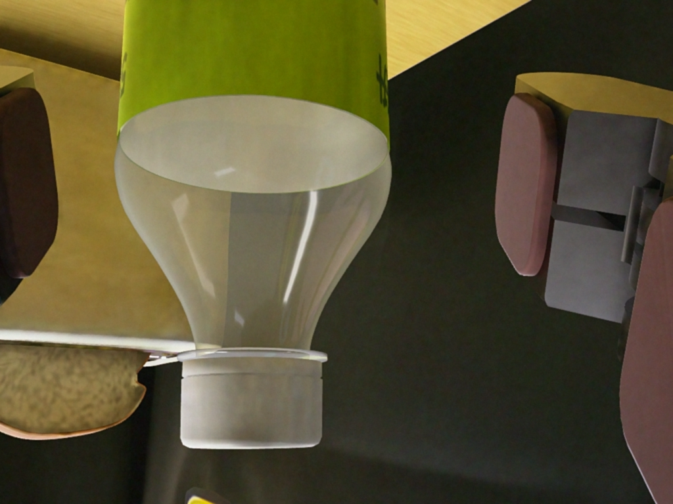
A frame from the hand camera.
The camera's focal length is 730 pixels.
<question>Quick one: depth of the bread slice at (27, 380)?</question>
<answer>38.8 cm</answer>
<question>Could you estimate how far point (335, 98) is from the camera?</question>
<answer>14.9 cm</answer>
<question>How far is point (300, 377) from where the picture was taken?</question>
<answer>15.1 cm</answer>
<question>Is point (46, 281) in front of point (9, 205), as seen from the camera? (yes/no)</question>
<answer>No</answer>
